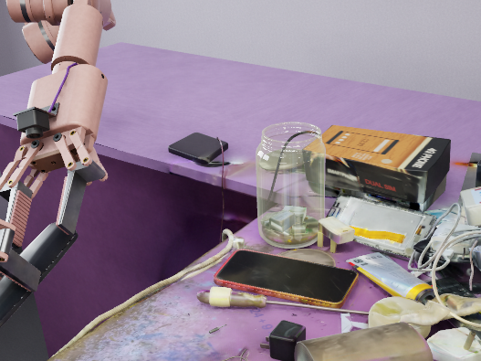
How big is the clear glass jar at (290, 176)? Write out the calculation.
Physical size ≈ 16.7 cm
Endpoints: (290, 121), (290, 248)
Size in the image = 248 - 121 = 127 px
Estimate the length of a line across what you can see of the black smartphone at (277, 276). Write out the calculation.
Physical size ≈ 16.7 cm
Endpoints: (221, 265), (351, 291)
Size in the image = √((351 - 221)² + (291 - 265)²) = 133 px
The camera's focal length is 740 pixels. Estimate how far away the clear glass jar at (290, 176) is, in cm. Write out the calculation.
Distance = focal length · physical size / size in the image = 740 · 16.7 / 127 = 97.3 cm
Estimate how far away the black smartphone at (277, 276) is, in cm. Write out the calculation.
Distance = focal length · physical size / size in the image = 740 · 16.7 / 133 = 92.9 cm
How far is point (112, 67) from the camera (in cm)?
175.2
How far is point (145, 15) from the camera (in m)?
2.573
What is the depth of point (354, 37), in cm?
223.7
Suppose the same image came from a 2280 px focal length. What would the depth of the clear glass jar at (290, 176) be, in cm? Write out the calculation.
Distance = focal length · physical size / size in the image = 2280 · 16.7 / 127 = 299.8 cm
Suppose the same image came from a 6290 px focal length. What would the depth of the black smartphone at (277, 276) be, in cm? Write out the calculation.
Distance = focal length · physical size / size in the image = 6290 · 16.7 / 133 = 789.8 cm
